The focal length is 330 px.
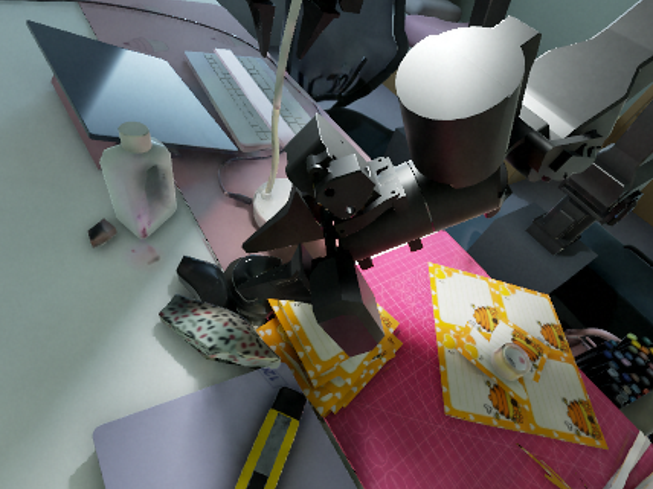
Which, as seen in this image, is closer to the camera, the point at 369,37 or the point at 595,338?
the point at 595,338

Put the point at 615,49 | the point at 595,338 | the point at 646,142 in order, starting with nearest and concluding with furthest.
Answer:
the point at 615,49 < the point at 646,142 < the point at 595,338

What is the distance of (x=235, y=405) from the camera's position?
247 millimetres

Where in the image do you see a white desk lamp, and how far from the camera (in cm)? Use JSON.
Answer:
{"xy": [272, 198], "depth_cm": 40.7}

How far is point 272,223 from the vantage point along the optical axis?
0.287m

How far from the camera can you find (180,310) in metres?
0.296

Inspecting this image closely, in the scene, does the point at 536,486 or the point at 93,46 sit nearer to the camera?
the point at 536,486

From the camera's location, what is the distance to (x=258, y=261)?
344 mm

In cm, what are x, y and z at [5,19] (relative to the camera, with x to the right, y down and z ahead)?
(-52.0, -36.3, 56.4)

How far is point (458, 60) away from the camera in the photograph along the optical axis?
158 millimetres

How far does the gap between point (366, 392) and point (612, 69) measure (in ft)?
0.992

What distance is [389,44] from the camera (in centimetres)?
125.1

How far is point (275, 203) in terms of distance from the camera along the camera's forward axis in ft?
1.322

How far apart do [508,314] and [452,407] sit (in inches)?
6.37

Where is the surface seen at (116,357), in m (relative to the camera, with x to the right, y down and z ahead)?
(-0.174, 0.095, 0.277)

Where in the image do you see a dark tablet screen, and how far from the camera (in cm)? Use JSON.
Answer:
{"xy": [113, 96], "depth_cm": 41.3}

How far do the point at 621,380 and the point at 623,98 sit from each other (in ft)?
1.720

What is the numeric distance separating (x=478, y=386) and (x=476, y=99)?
30.0 cm

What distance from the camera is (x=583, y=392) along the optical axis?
1.196ft

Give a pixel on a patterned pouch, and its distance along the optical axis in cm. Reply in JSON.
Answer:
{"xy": [229, 328], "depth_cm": 28.2}
